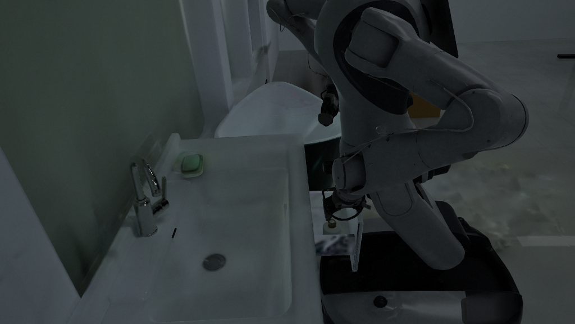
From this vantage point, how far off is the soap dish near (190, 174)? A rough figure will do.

1.27 m.

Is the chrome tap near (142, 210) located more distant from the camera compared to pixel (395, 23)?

Yes.

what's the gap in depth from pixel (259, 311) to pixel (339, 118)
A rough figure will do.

1.14 m.

